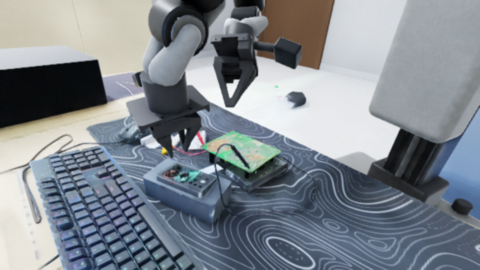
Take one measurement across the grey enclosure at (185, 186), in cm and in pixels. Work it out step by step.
Real size ~ 8.0 cm
Opposite edges: (176, 208), (194, 167)
Size in pixels = sqrt((194 - 176)**2 + (208 - 167)**2) = 45 px
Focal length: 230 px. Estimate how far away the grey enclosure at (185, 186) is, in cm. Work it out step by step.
Distance from the camera = focal length * real size / size in pixels = 230 * 8.0 / 45 = 40.9 cm
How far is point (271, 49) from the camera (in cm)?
39.4
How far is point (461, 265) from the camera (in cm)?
35.2
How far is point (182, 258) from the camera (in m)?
0.310
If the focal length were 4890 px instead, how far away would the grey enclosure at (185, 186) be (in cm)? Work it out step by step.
Distance from the camera = focal length * real size / size in pixels = 4890 * 8.0 / 45 = 869.3 cm
